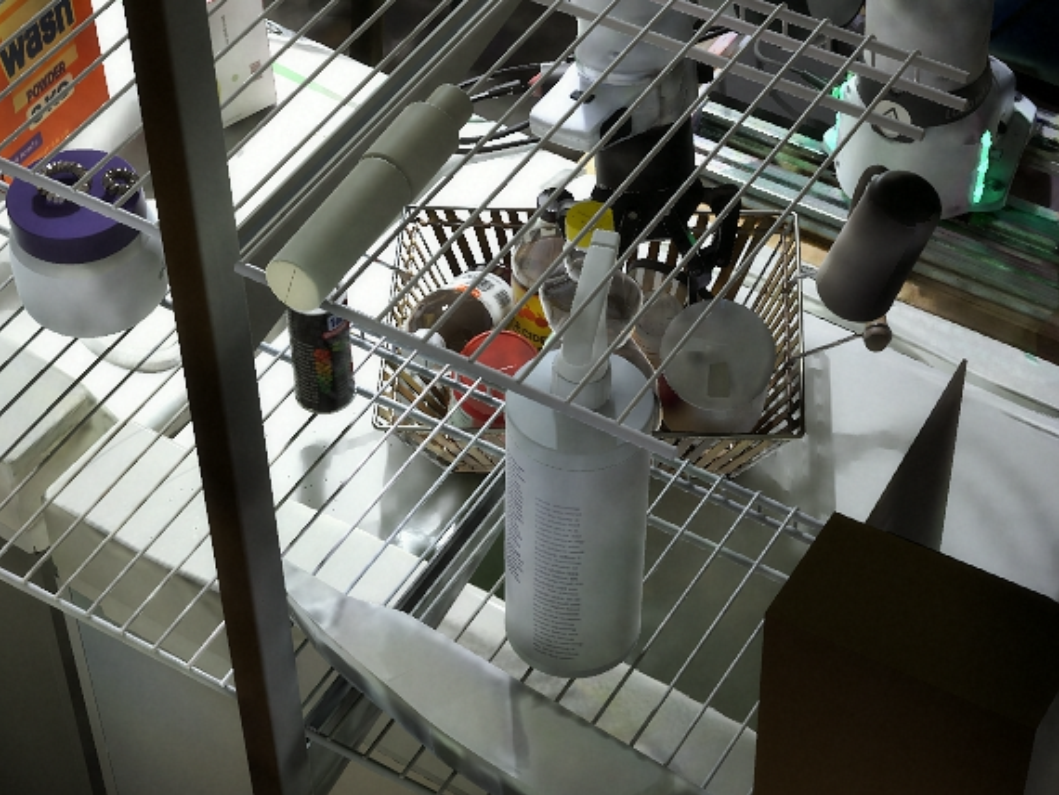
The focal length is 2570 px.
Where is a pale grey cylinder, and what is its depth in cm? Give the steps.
Pixel: (385, 181)
Edge pixels: (348, 174), (396, 217)
Size in pixels = √((396 - 348)² + (217 - 174)²) = 64 px
Physical size ≈ 2.9 cm
Distance from the camera = focal length × physical size / size in pixels = 2570 × 2.9 / 64 = 116.5 cm
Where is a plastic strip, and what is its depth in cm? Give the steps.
Pixel: (541, 768)
Edge pixels: (450, 766), (505, 672)
Size in pixels = √((505 - 450)² + (766 - 672)²) = 109 px
Physical size ≈ 6.2 cm
Distance from the camera = focal length × physical size / size in pixels = 2570 × 6.2 / 109 = 146.2 cm
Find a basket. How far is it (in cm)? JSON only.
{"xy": [712, 463], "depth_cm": 199.2}
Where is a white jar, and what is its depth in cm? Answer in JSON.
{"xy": [73, 312], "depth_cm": 168.7}
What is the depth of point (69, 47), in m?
2.278
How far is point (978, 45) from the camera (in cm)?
224.9
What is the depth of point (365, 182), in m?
1.188
